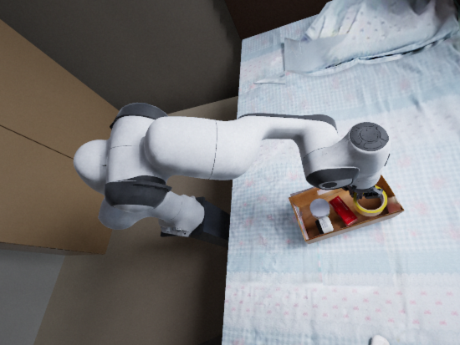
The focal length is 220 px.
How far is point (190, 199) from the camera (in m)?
0.956
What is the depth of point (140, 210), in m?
0.408
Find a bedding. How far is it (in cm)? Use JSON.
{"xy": [413, 17], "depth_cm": 93.4}
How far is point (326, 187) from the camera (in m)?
0.495
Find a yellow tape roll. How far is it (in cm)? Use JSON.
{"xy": [363, 212], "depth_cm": 68.0}
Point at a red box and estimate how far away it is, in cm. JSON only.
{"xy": [346, 220], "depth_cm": 73.3}
